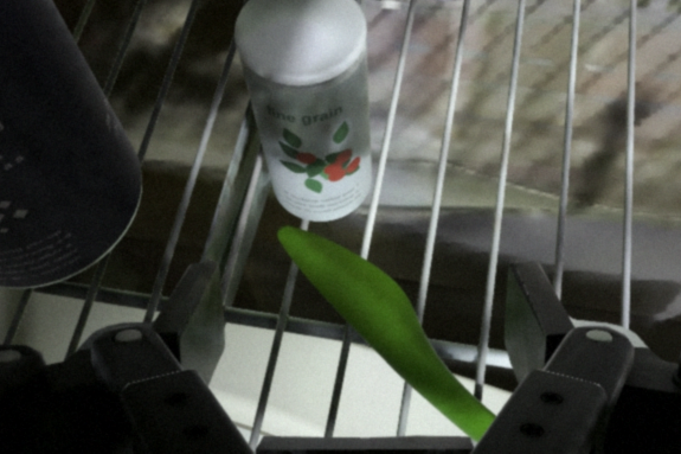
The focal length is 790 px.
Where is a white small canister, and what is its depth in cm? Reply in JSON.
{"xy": [316, 24], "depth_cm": 24.8}
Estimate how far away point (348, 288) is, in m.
0.297
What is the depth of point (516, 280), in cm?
16.8
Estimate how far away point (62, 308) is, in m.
0.498
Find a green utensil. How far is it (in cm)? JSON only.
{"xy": [399, 339], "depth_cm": 28.0}
